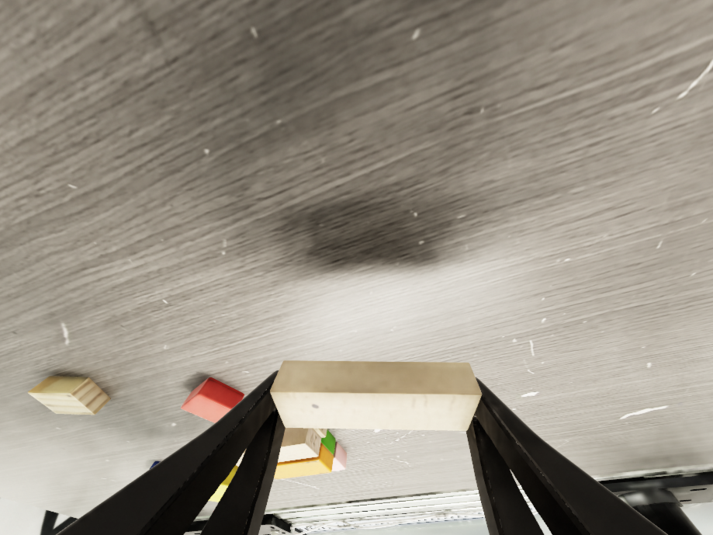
Prompt: Suppose you drive the end effector forward by 2 cm. Would you still come up short of the small natural wood cube seen at (77, 402)? (yes/no)
Response: Yes

Prompt: What is the lateral distance, with direction, from the gripper tips to the small natural wood cube seen at (77, 402)?
Response: 22.4 cm to the left

